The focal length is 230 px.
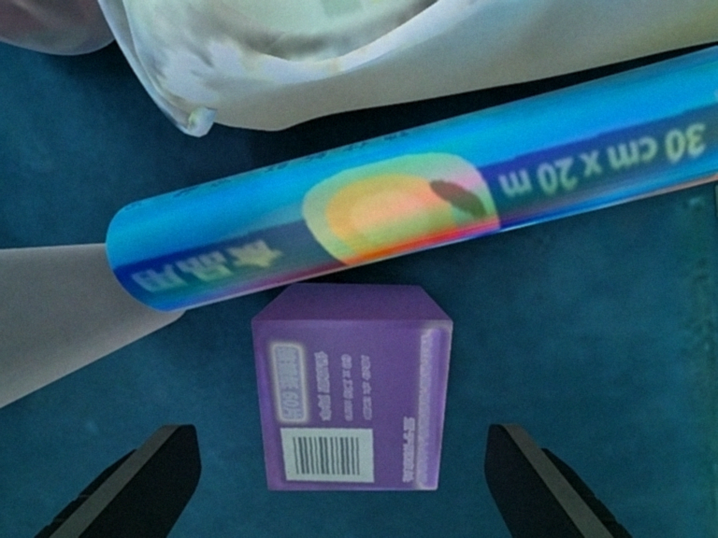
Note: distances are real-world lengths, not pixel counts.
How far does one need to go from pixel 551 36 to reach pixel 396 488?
0.539 feet

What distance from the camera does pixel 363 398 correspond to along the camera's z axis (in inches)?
3.09

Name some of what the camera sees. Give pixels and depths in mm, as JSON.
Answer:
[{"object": "purple box", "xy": [347, 362], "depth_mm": 76}, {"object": "blue food wrap box", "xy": [503, 190], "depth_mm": 68}]

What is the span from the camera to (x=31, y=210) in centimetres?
11.2

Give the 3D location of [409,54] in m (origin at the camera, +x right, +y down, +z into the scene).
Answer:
(0.014, -0.060, 0.063)

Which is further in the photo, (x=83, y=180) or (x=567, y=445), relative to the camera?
(x=567, y=445)

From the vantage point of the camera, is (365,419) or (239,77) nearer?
(239,77)

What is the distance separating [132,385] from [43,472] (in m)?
0.092

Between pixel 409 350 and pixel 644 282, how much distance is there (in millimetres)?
139

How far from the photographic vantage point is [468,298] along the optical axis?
119 mm

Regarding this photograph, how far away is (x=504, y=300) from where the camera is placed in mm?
119

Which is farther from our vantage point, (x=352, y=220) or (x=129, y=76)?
(x=129, y=76)

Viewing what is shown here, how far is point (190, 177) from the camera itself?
10.9cm

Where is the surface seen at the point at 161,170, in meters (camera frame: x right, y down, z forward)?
(-0.095, -0.047, 0.108)

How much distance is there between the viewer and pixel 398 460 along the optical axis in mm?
83

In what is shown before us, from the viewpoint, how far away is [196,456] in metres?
0.066

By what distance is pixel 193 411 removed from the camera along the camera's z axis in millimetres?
133

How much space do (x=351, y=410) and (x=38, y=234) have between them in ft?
0.582
